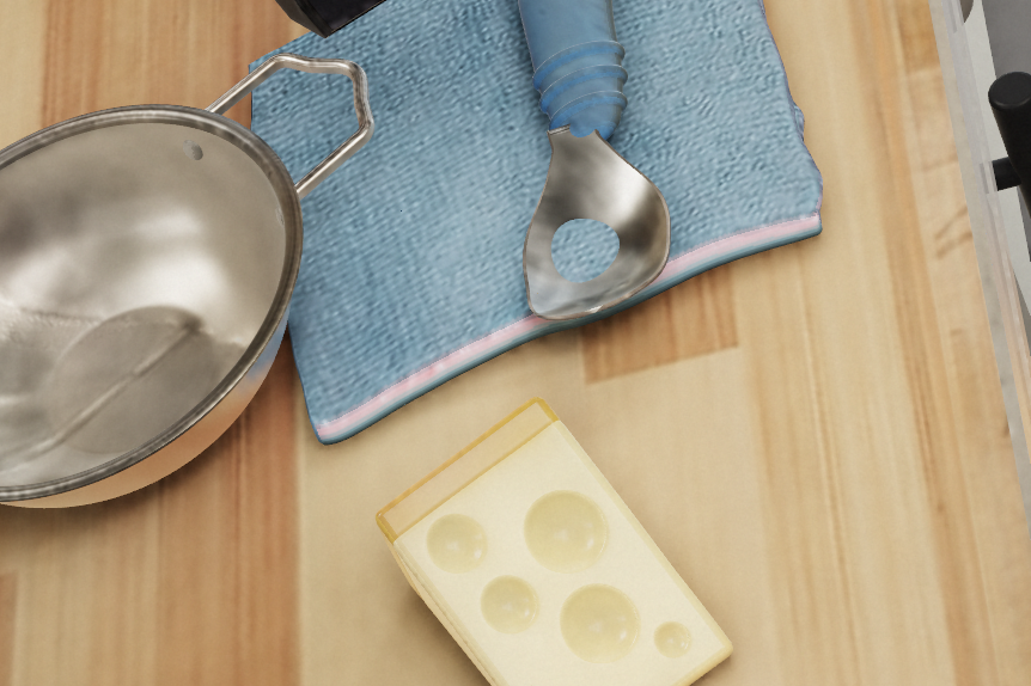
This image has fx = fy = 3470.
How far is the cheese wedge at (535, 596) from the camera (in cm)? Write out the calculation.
True size: about 3.8 cm
Endpoints: (464, 652), (637, 519)
Size in the image = sqrt((637 - 464)^2 + (652 - 519)^2) = 218 px
Depth = focal length * true size / size in the image = 3470 * 3.8 / 218 = 60.5 cm
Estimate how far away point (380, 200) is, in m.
0.69
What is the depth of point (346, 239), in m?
0.69
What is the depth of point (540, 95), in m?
0.69
